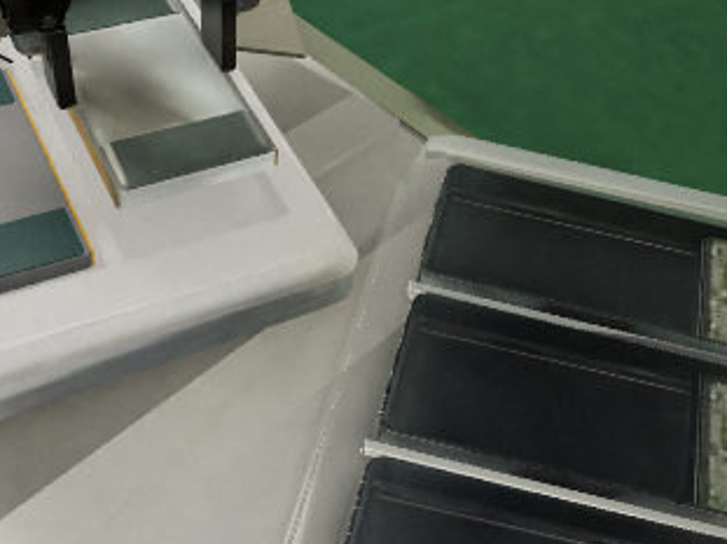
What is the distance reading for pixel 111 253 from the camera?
0.436 metres

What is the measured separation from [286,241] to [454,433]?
10.1 centimetres

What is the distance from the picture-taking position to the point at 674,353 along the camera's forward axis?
1.415ft

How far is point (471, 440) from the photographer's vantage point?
418mm

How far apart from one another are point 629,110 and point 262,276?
233 mm

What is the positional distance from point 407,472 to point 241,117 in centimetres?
15.2

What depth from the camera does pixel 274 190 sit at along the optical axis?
1.538 ft

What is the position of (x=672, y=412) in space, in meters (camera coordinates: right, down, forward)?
(0.120, 0.055, 0.435)

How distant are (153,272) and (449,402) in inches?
4.86

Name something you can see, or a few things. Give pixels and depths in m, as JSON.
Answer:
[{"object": "flat battery", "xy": [181, 106], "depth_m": 0.442}]

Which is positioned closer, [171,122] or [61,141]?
[171,122]

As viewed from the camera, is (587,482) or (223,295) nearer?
(587,482)

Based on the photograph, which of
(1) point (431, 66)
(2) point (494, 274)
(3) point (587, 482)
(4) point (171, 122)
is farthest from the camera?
(1) point (431, 66)

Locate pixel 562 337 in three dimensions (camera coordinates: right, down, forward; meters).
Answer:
(0.078, 0.026, 0.440)

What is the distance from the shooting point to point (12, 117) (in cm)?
47.8

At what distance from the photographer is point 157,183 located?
0.413 metres

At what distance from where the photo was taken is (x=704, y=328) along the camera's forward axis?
1.474ft

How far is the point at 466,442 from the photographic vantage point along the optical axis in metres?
0.417
